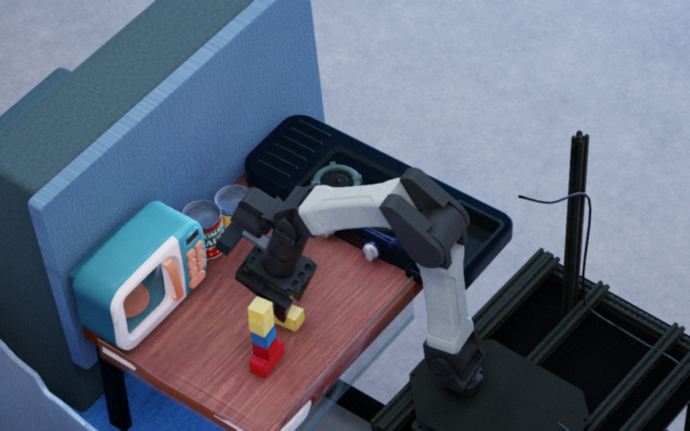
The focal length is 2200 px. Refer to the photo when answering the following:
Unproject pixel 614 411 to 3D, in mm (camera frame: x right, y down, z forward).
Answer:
(428, 310, 3492)

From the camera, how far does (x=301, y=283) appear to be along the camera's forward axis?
3.529 meters

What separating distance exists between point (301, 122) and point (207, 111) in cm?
25.6

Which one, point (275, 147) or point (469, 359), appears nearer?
point (469, 359)

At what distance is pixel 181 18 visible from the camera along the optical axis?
12.127 feet

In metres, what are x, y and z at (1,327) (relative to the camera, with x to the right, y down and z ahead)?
(-0.598, 0.195, 3.832)

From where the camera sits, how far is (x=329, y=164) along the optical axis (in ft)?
12.517

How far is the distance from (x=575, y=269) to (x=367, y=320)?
0.354 meters

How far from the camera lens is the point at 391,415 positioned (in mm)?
3481

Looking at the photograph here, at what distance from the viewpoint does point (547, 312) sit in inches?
144.31

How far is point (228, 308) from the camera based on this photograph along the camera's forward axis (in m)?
3.655

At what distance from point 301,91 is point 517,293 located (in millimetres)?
570

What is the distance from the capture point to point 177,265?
360.0 centimetres

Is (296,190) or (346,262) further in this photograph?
(346,262)

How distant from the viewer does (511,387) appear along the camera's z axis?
348.7cm

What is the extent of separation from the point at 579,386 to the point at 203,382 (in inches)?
23.93
